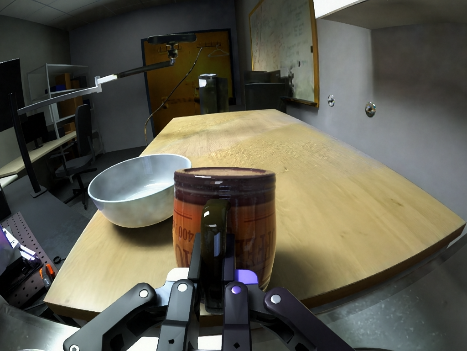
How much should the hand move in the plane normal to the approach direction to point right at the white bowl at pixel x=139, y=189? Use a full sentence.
Move the gripper 171 millimeters to the left and 100 millimeters down.
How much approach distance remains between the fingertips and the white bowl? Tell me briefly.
Around 232 millimeters forward.
